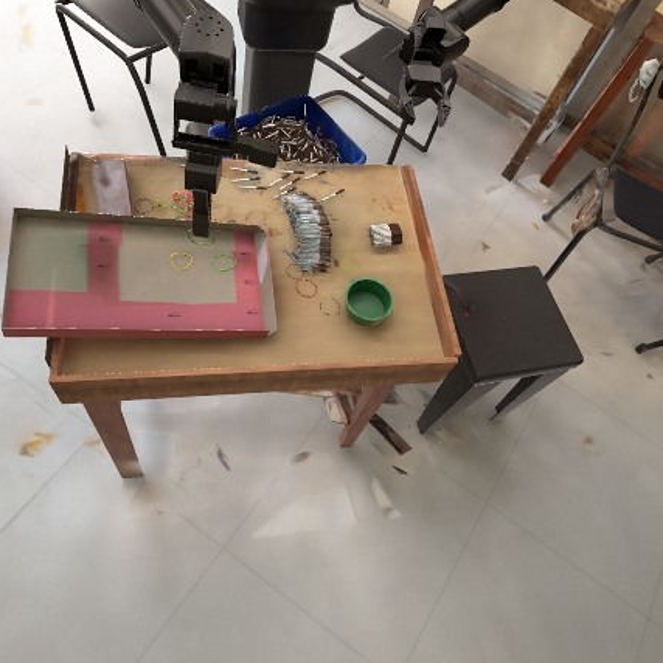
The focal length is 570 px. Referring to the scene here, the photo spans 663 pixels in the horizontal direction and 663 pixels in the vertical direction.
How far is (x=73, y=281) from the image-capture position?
1.027 m

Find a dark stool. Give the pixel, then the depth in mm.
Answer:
(494,315), 1596 mm

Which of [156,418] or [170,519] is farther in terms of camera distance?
[156,418]

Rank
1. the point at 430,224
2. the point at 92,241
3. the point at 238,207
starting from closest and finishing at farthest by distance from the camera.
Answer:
1. the point at 92,241
2. the point at 238,207
3. the point at 430,224

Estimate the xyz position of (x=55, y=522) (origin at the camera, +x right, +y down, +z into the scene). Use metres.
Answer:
(-0.771, 0.533, 1.609)

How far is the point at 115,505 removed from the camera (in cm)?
165.7

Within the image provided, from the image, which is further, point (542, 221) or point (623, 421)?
point (542, 221)

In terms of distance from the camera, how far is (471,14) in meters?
1.395

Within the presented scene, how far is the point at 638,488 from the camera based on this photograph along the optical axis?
1.993m

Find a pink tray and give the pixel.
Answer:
[50,297]

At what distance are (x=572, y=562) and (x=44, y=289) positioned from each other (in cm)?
171.4

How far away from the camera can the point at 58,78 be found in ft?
8.085

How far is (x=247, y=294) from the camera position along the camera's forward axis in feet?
3.705

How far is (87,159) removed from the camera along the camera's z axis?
1211 millimetres

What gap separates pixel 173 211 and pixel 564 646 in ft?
5.383

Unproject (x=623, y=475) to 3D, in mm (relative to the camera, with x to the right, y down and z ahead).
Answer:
(1040, 515, 2005)

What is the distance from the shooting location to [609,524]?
190.3cm

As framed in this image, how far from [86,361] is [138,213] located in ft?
1.113

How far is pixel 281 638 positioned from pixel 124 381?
0.975 meters
